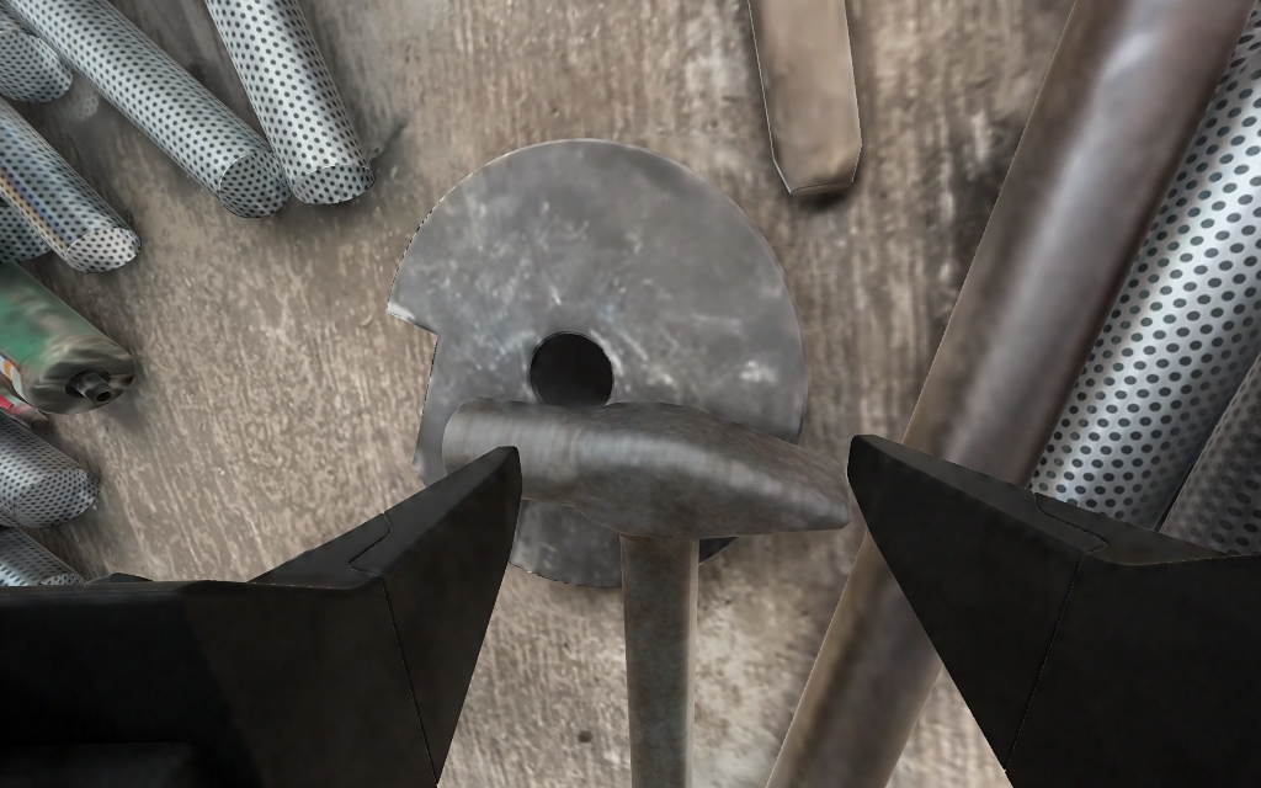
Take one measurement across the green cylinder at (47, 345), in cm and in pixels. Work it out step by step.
Physical size ≈ 6.2 cm
Edges: (14, 387), (75, 311)
Size in the image = √((75 - 14)² + (387 - 311)²) = 97 px
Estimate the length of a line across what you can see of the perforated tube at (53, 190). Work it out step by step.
Physical size ≈ 4.1 cm
Edges: (24, 220), (74, 170)
Size in the image = √((74 - 24)² + (220 - 170)²) = 71 px
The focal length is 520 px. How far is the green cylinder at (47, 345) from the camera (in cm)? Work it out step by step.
Distance from the camera = focal length · physical size / size in the image = 520 · 6.2 / 97 = 33.2 cm
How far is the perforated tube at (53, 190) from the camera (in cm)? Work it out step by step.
Distance from the camera = focal length · physical size / size in the image = 520 · 4.1 / 71 = 30.0 cm
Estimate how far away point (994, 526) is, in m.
0.07
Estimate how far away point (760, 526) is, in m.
0.16
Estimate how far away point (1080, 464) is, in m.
0.18
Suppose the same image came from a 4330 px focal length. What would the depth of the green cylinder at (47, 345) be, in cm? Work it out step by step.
Distance from the camera = focal length · physical size / size in the image = 4330 · 6.2 / 97 = 276.8 cm
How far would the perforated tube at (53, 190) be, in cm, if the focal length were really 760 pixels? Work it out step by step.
Distance from the camera = focal length · physical size / size in the image = 760 · 4.1 / 71 = 43.9 cm
